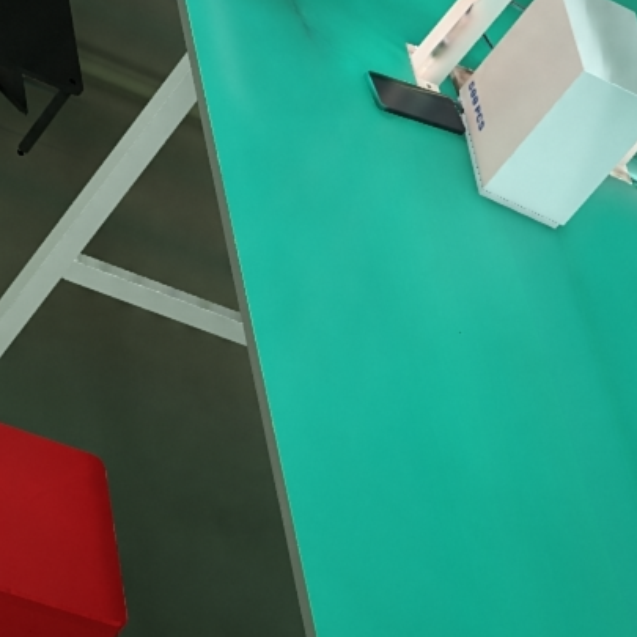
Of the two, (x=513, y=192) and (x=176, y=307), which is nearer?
(x=513, y=192)

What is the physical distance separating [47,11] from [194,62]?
807mm

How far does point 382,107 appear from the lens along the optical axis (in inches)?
166.82

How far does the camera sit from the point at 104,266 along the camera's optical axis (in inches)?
179.71

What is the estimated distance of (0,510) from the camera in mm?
3643

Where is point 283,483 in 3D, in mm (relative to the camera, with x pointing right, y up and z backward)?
(-40, -191, -3533)

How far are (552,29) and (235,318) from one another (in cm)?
75.6

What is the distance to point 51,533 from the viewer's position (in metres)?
3.67

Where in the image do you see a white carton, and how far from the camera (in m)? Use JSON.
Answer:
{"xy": [533, 140], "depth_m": 4.178}

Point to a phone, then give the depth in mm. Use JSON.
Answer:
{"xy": [389, 98], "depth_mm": 4258}

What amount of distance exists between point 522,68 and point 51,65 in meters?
0.85

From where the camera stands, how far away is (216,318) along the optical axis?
465.9cm

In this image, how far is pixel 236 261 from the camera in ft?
12.49

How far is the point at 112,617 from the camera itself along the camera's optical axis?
3.63m

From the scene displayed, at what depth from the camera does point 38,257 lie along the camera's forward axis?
453.3 cm

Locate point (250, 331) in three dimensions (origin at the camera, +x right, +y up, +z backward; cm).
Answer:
(-8.2, -1.5, -371.8)

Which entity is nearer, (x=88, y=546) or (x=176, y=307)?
(x=88, y=546)

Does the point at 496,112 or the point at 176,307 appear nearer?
the point at 496,112

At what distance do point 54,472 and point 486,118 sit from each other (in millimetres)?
908
